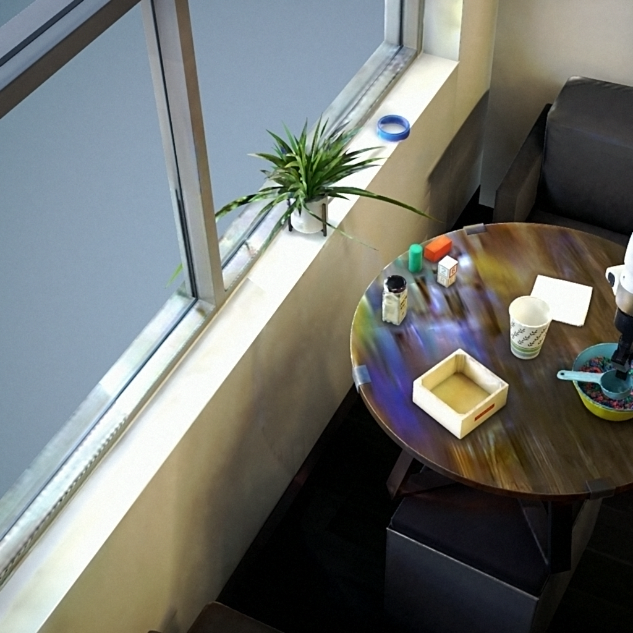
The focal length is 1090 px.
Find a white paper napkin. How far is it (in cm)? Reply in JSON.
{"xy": [571, 297], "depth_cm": 238.3}
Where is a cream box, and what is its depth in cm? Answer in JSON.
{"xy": [449, 388], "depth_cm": 221.0}
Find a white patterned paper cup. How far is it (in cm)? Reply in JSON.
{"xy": [528, 310], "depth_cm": 225.6}
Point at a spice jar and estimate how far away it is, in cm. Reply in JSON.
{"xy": [397, 308], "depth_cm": 230.4}
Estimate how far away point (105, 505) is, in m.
2.292
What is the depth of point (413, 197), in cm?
341.0
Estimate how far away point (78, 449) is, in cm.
235.0
